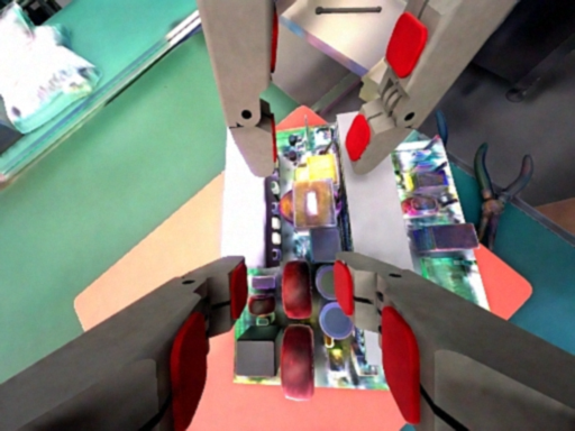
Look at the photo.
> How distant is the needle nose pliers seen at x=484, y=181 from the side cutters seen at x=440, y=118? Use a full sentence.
The direct distance between the side cutters seen at x=440, y=118 and the needle nose pliers seen at x=484, y=181 works out to 10.6 cm.
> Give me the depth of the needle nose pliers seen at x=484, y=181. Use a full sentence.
From the viewpoint of this photo, the needle nose pliers seen at x=484, y=181 is 23.6 cm away.
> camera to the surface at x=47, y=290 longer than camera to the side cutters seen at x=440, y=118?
yep
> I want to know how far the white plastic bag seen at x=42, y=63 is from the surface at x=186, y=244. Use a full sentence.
The straight-line distance between the white plastic bag seen at x=42, y=63 and the surface at x=186, y=244 is 53.7 cm.
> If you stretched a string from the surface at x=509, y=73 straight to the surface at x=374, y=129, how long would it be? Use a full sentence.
The straight-line distance between the surface at x=509, y=73 and the surface at x=374, y=129 is 138.8 cm.
